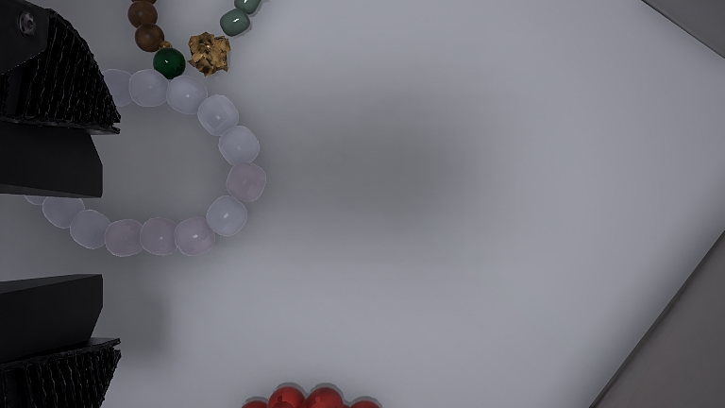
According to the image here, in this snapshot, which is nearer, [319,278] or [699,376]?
[699,376]

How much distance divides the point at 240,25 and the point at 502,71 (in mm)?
86

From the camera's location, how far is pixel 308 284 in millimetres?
235

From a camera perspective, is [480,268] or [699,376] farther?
[480,268]

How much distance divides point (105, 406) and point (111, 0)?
136mm

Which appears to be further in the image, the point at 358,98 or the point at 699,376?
the point at 358,98

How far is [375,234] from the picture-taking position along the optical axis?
9.22 inches

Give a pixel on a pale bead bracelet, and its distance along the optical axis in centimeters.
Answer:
(244,147), 22.6 centimeters

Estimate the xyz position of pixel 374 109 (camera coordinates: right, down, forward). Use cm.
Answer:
(0.4, -3.1, 23.6)

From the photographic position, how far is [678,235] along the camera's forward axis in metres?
0.228

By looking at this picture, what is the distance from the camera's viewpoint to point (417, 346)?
0.761 feet

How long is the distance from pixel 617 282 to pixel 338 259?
0.292 feet

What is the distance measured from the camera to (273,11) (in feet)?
0.784

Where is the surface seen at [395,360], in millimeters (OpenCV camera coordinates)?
(10, 50, 232)

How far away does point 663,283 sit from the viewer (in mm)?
228

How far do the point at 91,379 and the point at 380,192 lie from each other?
106 mm

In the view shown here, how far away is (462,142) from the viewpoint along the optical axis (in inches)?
9.19

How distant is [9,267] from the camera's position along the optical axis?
247 mm
